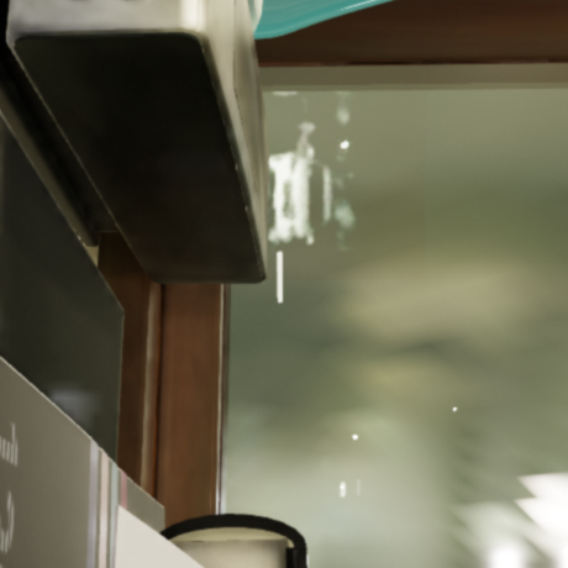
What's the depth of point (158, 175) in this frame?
~28.4 centimetres
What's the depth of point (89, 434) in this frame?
~28.5 centimetres
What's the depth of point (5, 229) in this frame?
~20.8 centimetres
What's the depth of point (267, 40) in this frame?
~45.5 centimetres
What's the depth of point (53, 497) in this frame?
~20.3 centimetres
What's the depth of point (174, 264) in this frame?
~35.8 centimetres
